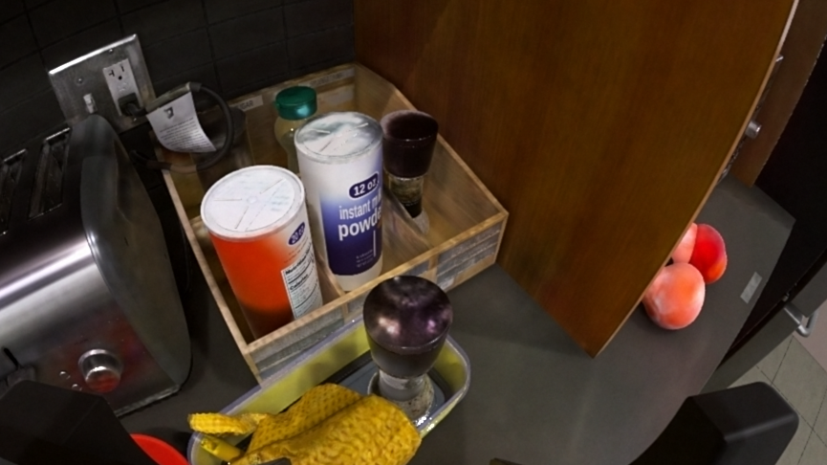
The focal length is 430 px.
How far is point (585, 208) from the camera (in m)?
0.35
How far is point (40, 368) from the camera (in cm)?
26.2
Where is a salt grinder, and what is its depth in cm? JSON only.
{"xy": [397, 341], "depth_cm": 26.7}
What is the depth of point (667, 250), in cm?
29.3
